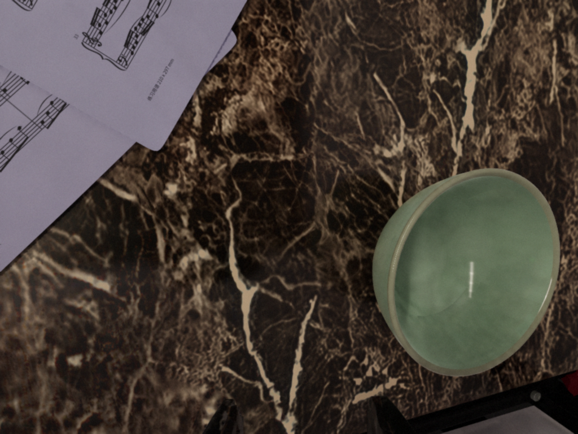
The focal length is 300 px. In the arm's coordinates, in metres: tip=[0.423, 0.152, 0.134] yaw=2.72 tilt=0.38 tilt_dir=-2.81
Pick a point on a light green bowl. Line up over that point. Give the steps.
Light green bowl: pixel (500, 237)
Where the gripper would land: (253, 285)
Error right in the image ≈ 0.161 m
Error up in the image ≈ 0.026 m
Image right, in the arm's axes = (cos(yaw), sin(yaw)) = (cos(2.72), sin(2.72)) = (-0.912, 0.409)
Image up, in the arm's axes = (-sin(yaw), cos(yaw)) = (-0.409, -0.912)
Move = error right * image right + error up * image up = 0.161 * (-0.912, 0.409) + 0.026 * (-0.409, -0.912) = (-0.157, 0.042) m
Target = tip + move = (0.423, 0.152) + (-0.157, 0.042) = (0.266, 0.194) m
Distance to move = sqrt((-0.157)^2 + 0.042^2) = 0.163 m
Lined up to begin with (within 0.02 m)? 0.163 >= 0.02, so no
